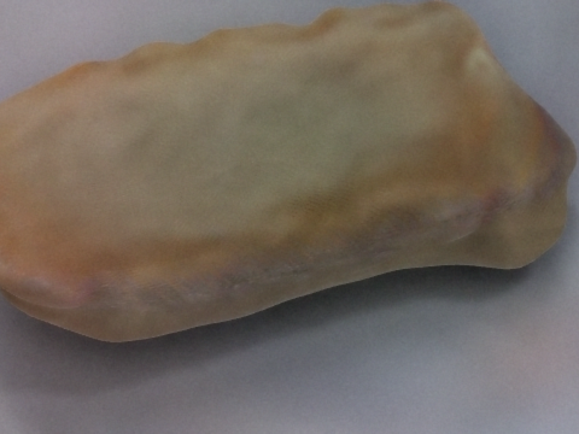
sensor-to-spot at pixel column 543, row 128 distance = 526mm
the spot at pixel column 448, row 66 camera range = 519mm
distance between the spot at pixel column 448, row 66 and the spot at pixel column 142, row 261 = 88mm
estimated 3D distance, the spot at pixel column 159, row 286 to the spot at pixel column 109, row 164 = 32mm
the spot at pixel column 109, row 164 camera distance = 507mm
